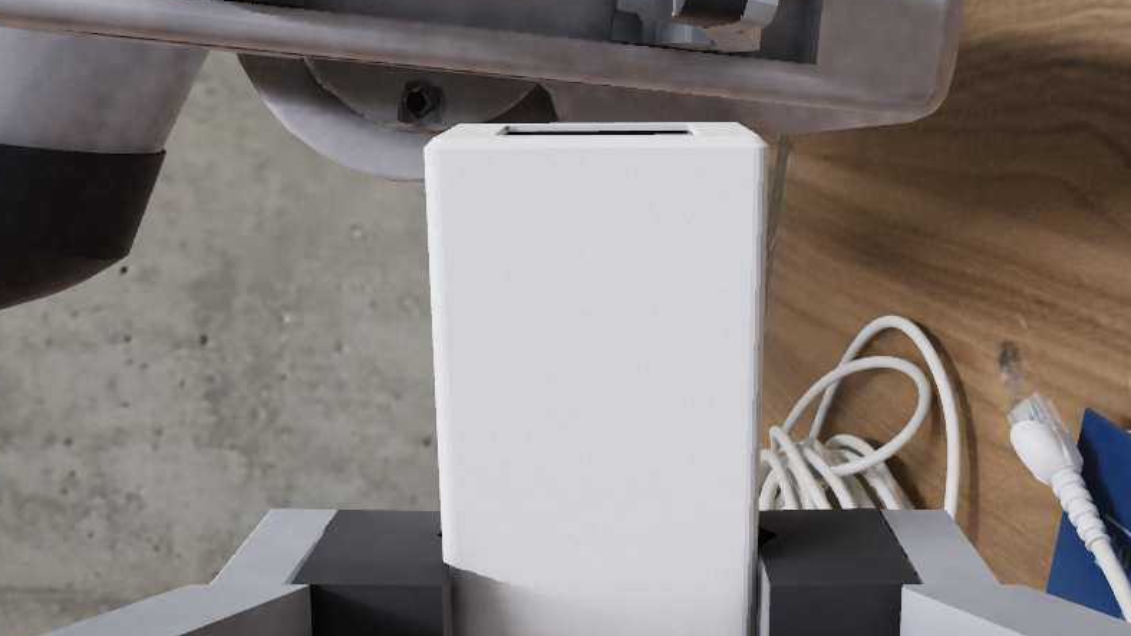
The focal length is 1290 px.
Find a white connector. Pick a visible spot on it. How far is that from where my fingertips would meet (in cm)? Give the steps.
Where the fingertips would meet: at (609, 596), depth ≈ 10.0 cm
White connector: at (551, 277), depth ≈ 7.9 cm
Ahead = object depth - fingertip depth = 7.9 - 10.0 = -2.1 cm
Right of the fingertips ≈ -0.3 cm
Down from the fingertips ≈ -2.4 cm
Straight-line distance = √(ahead² + right² + down²) = √((-2.1)² + (-0.3)² + (-2.4)²) = 3.2 cm
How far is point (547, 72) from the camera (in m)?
0.236
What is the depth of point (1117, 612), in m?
0.329
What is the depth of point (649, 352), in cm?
8.0
